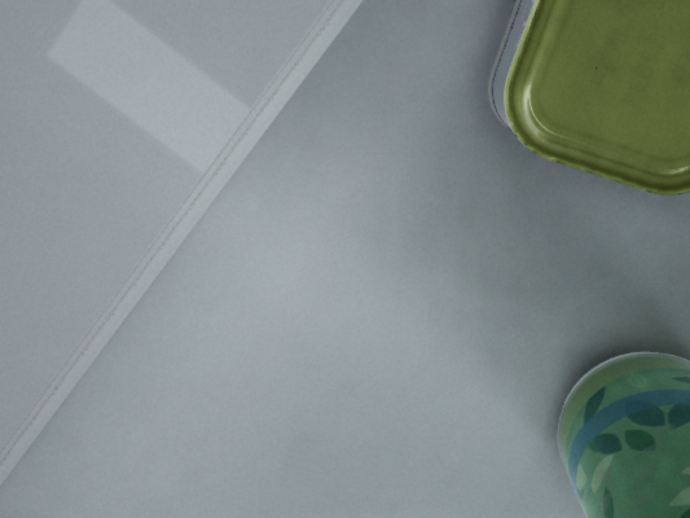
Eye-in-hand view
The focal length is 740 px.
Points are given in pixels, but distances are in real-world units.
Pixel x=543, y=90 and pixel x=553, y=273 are eight centimetres apart.
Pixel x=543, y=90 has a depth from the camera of eighteen centimetres.
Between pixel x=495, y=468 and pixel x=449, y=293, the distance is seven centimetres.
